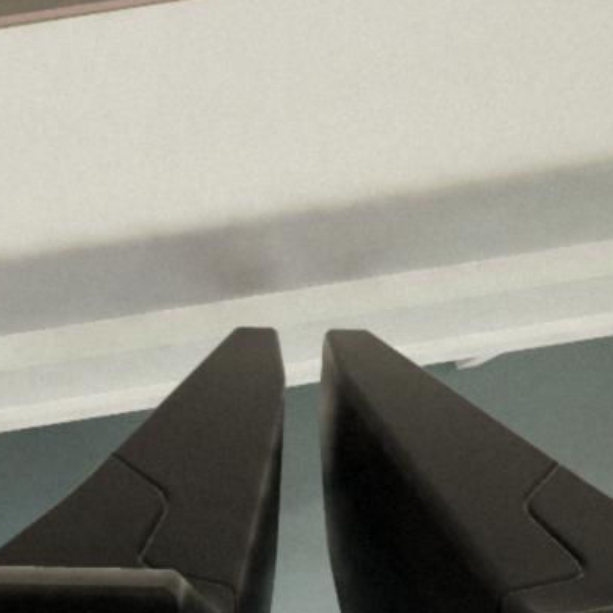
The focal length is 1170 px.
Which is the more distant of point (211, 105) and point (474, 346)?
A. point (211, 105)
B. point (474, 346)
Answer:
B. point (474, 346)
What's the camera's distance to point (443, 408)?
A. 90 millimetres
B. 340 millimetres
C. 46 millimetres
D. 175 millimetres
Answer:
A. 90 millimetres
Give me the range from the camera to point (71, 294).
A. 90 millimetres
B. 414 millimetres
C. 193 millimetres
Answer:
A. 90 millimetres
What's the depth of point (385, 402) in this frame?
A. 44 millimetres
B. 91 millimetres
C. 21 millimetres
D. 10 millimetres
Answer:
B. 91 millimetres
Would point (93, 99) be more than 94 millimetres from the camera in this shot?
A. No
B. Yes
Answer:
A. No
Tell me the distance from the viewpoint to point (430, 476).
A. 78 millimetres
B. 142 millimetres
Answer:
A. 78 millimetres
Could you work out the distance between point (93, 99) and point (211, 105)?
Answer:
8 millimetres
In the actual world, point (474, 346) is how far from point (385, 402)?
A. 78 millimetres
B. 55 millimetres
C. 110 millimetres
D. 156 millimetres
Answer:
C. 110 millimetres
